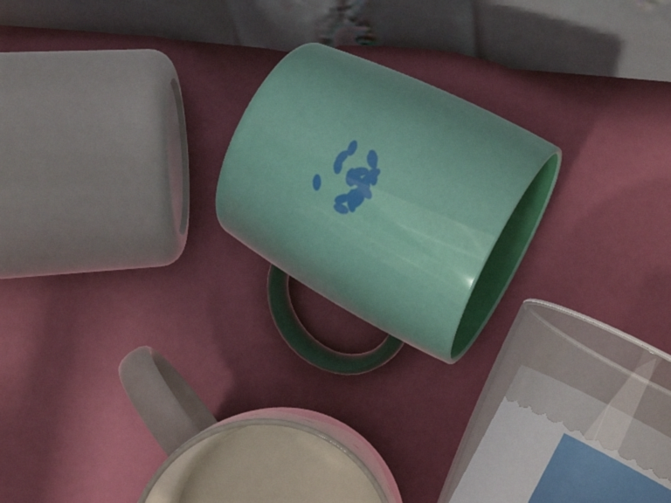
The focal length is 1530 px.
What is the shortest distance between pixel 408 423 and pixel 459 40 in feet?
0.468

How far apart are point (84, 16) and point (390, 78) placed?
0.161 meters

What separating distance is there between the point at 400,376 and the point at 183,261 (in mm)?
90

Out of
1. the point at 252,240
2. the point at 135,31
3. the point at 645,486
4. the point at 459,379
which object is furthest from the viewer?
the point at 135,31

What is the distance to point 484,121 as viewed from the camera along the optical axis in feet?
1.597

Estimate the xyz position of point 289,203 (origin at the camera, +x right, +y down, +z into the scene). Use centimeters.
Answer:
(-1.4, -1.5, 48.5)

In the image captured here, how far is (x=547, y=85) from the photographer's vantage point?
1.892 ft

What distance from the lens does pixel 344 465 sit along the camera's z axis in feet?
1.772

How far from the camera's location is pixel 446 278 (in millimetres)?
469

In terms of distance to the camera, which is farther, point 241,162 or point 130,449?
point 130,449

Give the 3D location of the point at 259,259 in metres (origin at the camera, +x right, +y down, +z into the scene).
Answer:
(-0.027, 0.003, 0.556)

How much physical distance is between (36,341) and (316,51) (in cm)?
15.6

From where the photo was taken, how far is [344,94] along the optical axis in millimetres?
486

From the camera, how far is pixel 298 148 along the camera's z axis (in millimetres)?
482

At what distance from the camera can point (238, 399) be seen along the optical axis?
55.6 cm

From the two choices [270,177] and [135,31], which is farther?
[135,31]

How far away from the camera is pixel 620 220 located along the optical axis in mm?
560

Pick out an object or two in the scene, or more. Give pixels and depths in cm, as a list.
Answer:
- teal green cup (428,272): 47.0 cm
